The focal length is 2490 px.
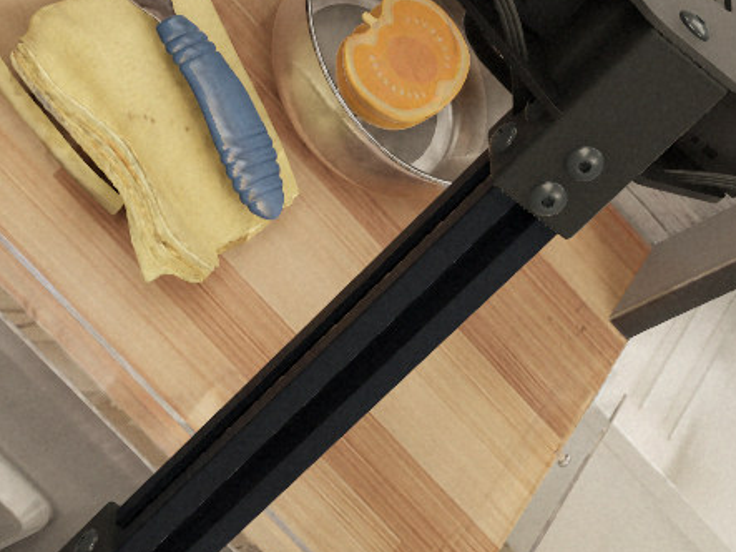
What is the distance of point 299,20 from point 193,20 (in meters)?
0.04

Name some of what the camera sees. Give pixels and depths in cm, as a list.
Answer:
- yellow napkin (92,39): 90.4 cm
- orange toy food (379,59): 95.4 cm

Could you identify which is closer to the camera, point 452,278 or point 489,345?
point 452,278

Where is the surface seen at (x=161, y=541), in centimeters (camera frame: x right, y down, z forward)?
(-5.1, 6.6, 61.9)

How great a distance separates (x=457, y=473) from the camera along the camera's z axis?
95.2 cm

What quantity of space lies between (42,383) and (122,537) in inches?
11.97

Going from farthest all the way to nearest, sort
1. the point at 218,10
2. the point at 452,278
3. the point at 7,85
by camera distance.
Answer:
the point at 218,10, the point at 7,85, the point at 452,278

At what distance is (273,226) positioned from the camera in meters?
0.94

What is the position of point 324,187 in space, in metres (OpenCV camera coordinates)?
(-0.017, -0.034, 0.959)

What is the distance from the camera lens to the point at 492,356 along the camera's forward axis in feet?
3.22

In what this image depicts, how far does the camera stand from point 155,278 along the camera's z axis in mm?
860

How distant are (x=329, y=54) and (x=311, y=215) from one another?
2.83 inches

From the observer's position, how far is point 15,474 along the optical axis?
38.14 inches

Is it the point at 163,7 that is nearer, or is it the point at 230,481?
the point at 230,481

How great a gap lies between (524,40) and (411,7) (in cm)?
41.9

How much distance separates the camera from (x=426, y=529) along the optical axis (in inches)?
36.75

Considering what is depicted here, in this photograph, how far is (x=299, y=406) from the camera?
59.7 centimetres

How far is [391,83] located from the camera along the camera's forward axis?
952 mm
